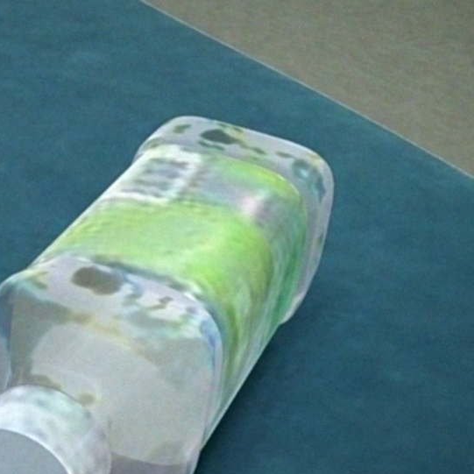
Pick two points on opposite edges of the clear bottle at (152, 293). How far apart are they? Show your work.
True size: about 6.5 cm
Endpoints: (60, 235), (258, 359)
Apparent size = sqrt((258 - 60)^2 + (359 - 235)^2) = 234 px
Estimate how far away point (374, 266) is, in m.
0.501
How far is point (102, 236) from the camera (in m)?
0.385
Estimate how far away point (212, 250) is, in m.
0.387
